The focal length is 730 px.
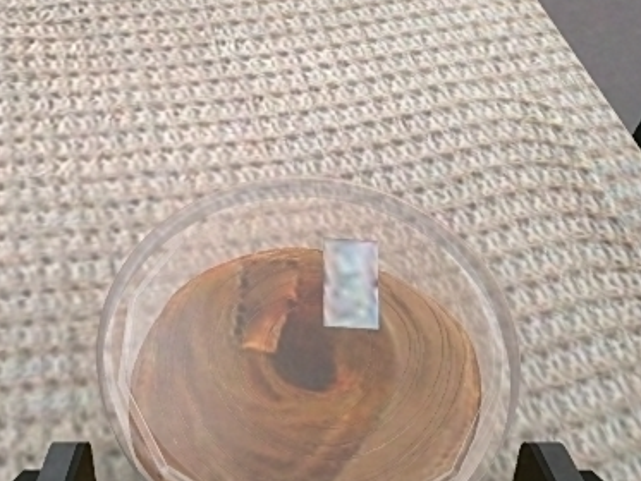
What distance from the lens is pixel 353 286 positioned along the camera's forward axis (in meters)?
0.153

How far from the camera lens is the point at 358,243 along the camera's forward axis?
16.0cm

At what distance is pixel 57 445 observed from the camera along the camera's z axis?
13.5 cm

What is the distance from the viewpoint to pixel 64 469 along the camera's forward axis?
0.129m

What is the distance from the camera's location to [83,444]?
5.35 inches

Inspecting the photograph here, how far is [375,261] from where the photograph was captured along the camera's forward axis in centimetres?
15.8

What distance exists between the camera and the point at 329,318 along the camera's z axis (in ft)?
0.486
